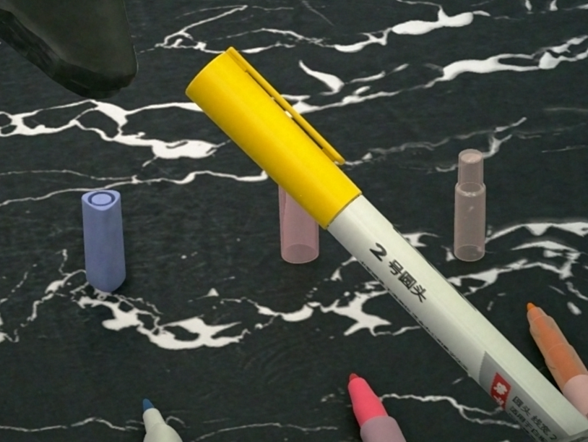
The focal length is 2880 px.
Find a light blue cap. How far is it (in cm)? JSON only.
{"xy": [96, 250], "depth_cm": 88.1}
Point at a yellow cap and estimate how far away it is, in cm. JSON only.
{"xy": [248, 105], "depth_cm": 58.4}
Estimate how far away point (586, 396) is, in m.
0.82
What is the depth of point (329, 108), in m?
0.98
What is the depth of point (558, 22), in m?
1.02
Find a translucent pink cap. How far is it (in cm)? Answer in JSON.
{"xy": [469, 182], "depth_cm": 88.1}
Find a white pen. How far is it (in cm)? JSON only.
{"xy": [420, 287], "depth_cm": 57.7}
